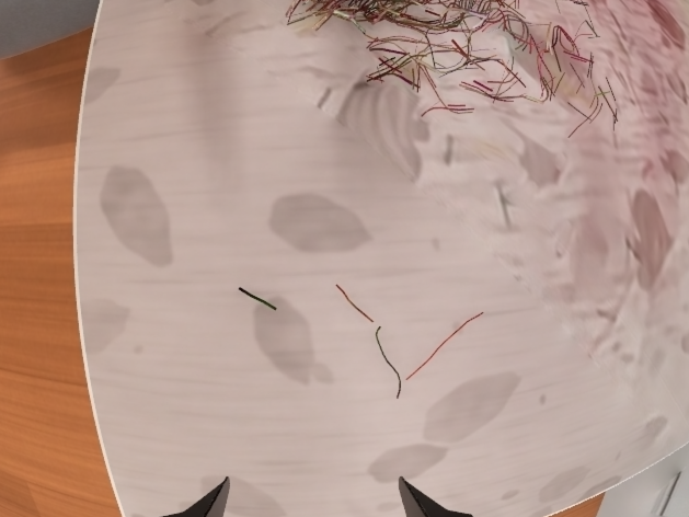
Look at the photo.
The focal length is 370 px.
Gripper-view vertical move to the scattered short colored wires at 478,14: up
end effector advance needed to reach the scattered short colored wires at 478,14 (metres): 0.06
delta to the point at 107,164 (gripper frame) (metres; positive means right and up and forward): -0.11, +0.12, +0.07
end effector lateral offset to the scattered short colored wires at 478,14 (metres; use signs: + is right): +0.10
